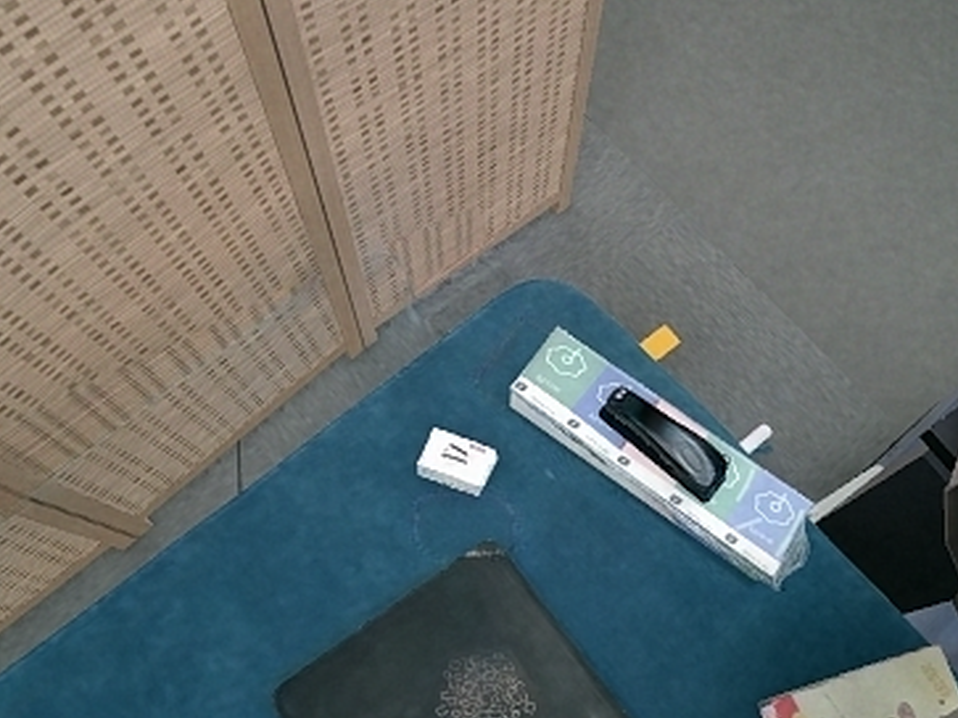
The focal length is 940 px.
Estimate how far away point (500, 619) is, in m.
0.792
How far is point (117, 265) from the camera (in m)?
1.011
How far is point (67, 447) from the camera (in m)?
1.183
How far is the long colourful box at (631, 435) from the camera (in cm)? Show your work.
Physical size ~ 29.1 cm
Edge pixels: (528, 364), (807, 557)
Apparent size = sqrt((807 - 528)**2 + (557 - 364)**2) = 339 px
Depth = focal length * physical size / apparent size = 940 * 29.1 / 339 = 80.7 cm
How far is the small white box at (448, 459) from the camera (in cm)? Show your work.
Physical size ~ 6.1 cm
Edge pixels: (425, 450), (490, 475)
Apparent size = sqrt((490 - 425)**2 + (475 - 450)**2) = 70 px
Depth = focal length * physical size / apparent size = 940 * 6.1 / 70 = 81.9 cm
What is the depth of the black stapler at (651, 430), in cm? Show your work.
Physical size ~ 11.8 cm
Edge pixels: (606, 397), (722, 484)
Apparent size = sqrt((722 - 606)**2 + (484 - 397)**2) = 145 px
Depth = focal length * physical size / apparent size = 940 * 11.8 / 145 = 76.5 cm
